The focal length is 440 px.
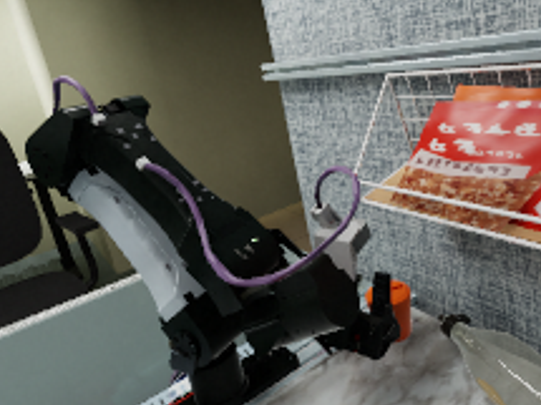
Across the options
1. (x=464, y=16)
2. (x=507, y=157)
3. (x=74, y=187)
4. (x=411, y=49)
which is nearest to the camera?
(x=507, y=157)

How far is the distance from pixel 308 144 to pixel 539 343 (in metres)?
0.518

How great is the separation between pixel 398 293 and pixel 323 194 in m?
0.307

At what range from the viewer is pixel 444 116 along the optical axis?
0.469 metres

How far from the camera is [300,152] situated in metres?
0.877

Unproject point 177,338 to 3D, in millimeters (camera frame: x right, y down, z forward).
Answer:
(-92, 149, 544)

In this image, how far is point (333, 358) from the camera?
2.039 feet

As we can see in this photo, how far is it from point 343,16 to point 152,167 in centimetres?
36.7

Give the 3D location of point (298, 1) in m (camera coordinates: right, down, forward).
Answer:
(0.052, -0.340, 0.723)

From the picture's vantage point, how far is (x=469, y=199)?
42.1 centimetres

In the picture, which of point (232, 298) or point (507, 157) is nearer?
point (507, 157)

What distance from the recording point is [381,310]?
512mm

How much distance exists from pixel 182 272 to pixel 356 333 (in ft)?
0.709

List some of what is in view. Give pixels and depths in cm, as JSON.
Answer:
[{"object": "red food packet", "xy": [527, 139], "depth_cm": 37.1}]

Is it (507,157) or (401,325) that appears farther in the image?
(401,325)

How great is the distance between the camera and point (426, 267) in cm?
66.7

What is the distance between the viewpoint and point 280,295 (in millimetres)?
451

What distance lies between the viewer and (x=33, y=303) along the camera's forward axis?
1.759 m
